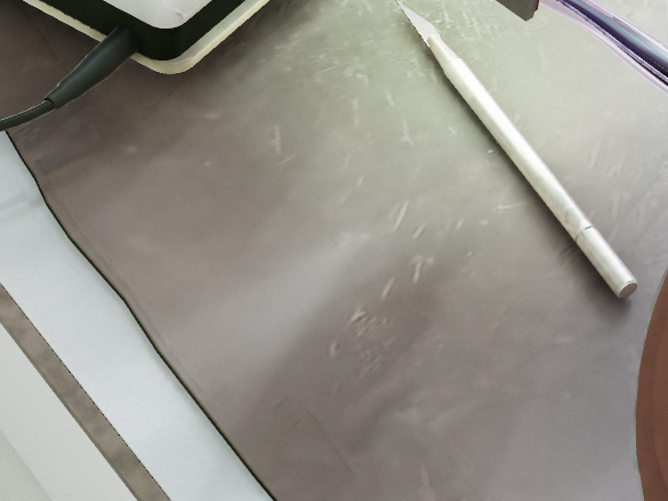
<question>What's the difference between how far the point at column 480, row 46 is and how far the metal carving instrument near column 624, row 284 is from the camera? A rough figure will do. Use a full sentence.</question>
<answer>Compared with the metal carving instrument near column 624, row 284, the point at column 480, row 46 is farther from the lens by 8 cm.</answer>
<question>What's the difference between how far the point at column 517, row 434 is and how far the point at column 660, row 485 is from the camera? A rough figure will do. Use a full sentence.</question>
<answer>Compared with the point at column 660, row 485, the point at column 517, row 434 is farther from the lens by 23 cm.</answer>
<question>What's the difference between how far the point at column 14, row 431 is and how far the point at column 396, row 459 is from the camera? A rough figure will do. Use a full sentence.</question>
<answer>Compared with the point at column 396, row 459, the point at column 14, row 431 is farther from the lens by 8 cm.</answer>
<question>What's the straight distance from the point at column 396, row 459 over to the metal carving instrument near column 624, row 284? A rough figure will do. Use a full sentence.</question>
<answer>The actual distance between the point at column 396, row 459 and the metal carving instrument near column 624, row 284 is close to 10 cm.</answer>
